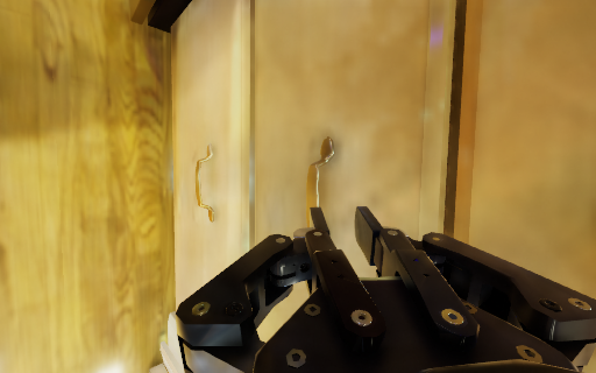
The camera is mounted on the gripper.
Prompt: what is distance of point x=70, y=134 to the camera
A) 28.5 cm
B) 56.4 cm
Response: B

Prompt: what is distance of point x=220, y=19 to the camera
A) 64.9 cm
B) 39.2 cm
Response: B

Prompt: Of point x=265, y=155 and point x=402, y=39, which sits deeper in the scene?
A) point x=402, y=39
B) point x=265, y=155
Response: B

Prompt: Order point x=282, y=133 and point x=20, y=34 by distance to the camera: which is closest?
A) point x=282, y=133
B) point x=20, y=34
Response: A

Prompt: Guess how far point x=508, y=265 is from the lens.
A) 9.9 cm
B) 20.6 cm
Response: A

